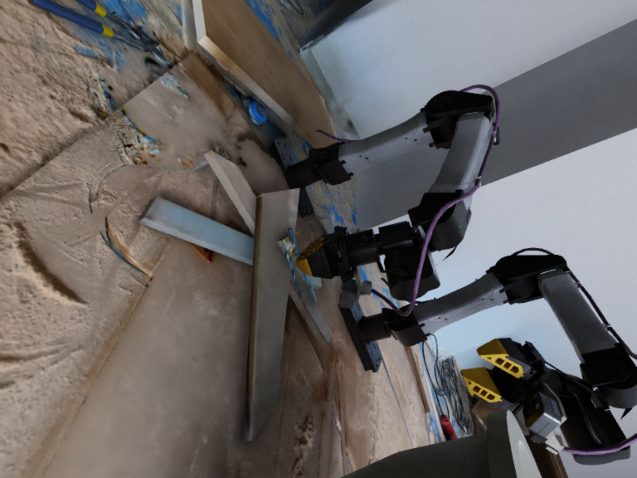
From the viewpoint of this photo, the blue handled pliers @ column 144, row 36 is 0.552 meters away.
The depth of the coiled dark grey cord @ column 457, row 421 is 1.592 meters.
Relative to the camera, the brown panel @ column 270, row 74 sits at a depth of 0.856 meters.
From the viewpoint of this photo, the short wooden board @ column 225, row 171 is 0.544 meters away.
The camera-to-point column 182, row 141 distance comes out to 0.531 meters.
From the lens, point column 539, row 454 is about 1.715 meters away.
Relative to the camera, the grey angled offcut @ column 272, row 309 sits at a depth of 0.518 meters.
